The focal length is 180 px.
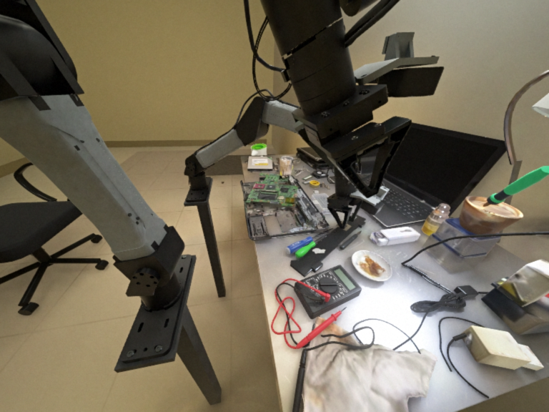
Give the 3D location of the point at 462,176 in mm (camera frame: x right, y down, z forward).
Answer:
(611, -96, 591)

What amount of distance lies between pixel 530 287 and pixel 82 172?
0.672 m

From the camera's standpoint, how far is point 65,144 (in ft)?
0.585

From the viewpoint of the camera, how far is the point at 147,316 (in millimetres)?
321

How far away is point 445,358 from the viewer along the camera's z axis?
299 millimetres

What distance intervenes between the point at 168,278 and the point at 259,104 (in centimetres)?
42.1

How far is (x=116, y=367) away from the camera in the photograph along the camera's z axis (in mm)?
270

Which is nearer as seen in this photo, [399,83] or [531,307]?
[399,83]

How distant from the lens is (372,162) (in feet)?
1.471

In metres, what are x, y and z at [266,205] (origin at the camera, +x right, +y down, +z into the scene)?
(-0.027, -0.001, 0.665)

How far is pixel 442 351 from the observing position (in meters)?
0.308

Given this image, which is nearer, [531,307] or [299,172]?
[531,307]

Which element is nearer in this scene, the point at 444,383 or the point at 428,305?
the point at 444,383

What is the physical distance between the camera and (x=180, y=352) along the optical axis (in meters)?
0.452

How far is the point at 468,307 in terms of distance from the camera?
0.374m

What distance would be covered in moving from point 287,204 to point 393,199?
419 mm

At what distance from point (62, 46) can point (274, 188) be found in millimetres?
586
